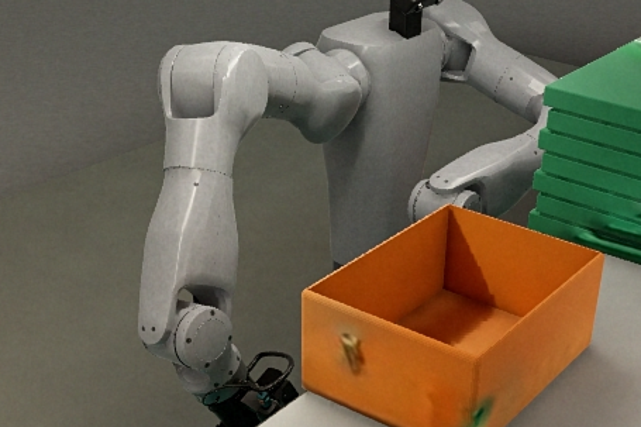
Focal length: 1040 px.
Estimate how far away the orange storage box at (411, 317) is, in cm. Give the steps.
Actual size: about 25.3 cm
Edges: (311, 285), (566, 367)
Apparent size = sqrt((566 - 311)^2 + (367 - 285)^2) = 268 px
Distance = focal length * actual size / apparent size = 1040 * 25.3 / 268 = 98.2 cm
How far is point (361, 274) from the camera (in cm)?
96.1
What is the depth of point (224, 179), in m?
1.259
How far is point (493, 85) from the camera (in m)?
1.784
